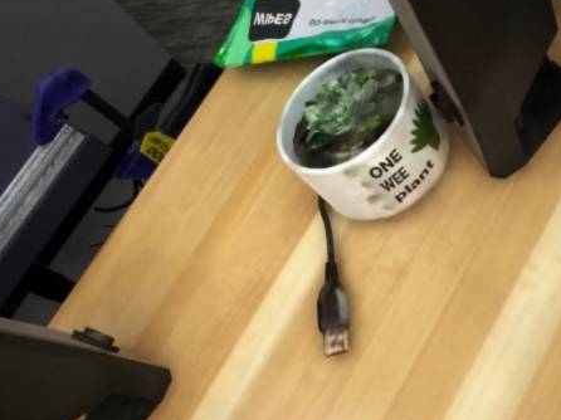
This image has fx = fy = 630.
- For this image, is the black cable near <327, 302> less than 60 cm away from the camera?
- yes
- Estimate depth: pixel <374, 147>. In centimeters, please. No need to be exact.
- That's 30 cm.
- How much further from the lens than pixel <473, 53> is pixel <288, 268>, in centimeters? No need to be exact.
- Depth difference is 12 cm.
- What depth does the camera see pixel <247, 357> at, in centimeters? No need to be exact.
- Maybe 35 cm.
- Which of the two, pixel <159, 108> or pixel <406, 415>, is further from the camera?
- Pixel <159, 108> is the more distant one.
- Estimate the distance between the camera and pixel <229, 306>. In centimeters, please. No need to be exact.
- Pixel <229, 306> sits about 38 cm away.
